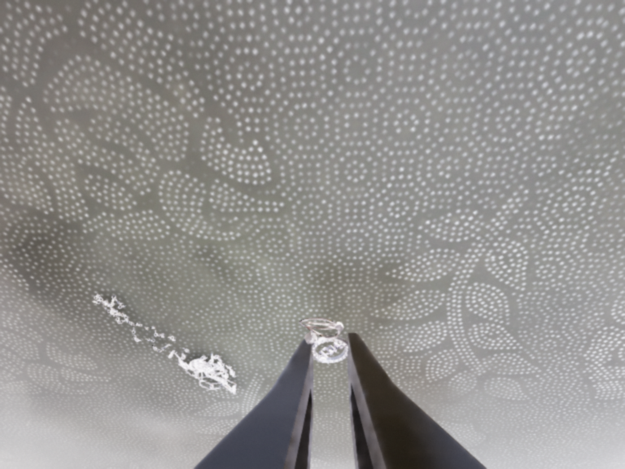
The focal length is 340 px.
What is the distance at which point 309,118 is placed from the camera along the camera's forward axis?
0.116 m

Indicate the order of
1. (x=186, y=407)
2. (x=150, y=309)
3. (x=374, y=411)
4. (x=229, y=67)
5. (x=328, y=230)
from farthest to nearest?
(x=186, y=407)
(x=150, y=309)
(x=328, y=230)
(x=229, y=67)
(x=374, y=411)

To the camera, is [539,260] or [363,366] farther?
[539,260]

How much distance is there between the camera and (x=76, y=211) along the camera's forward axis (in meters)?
0.141

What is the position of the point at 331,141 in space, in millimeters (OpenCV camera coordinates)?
(7, -33, 120)

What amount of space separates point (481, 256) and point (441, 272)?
18 millimetres

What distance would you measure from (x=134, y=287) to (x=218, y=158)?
0.278 ft

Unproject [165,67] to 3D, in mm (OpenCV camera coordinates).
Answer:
(-48, -54, 109)

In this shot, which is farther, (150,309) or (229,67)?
(150,309)

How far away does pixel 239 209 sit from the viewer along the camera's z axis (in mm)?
137

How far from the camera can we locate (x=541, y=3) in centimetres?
9.6

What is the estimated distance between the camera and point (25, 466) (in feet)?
0.926

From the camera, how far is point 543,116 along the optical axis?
0.114 metres

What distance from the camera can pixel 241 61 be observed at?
10.7 cm

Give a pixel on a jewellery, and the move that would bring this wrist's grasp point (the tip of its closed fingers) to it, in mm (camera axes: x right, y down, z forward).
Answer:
(309, 337), offset (-7, -7, -8)

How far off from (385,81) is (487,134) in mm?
41

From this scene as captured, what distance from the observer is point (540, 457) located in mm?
246

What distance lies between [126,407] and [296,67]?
0.238 metres
